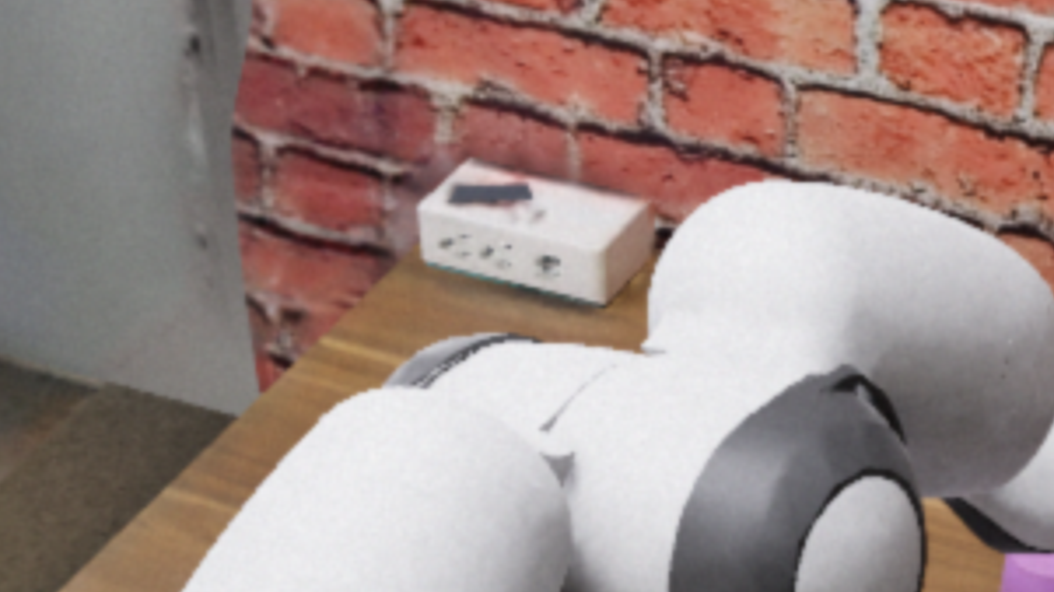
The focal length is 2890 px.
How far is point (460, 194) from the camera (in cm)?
189.7
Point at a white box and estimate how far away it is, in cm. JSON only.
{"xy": [463, 229], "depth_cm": 188.0}
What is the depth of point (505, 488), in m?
0.890
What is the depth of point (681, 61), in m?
1.840
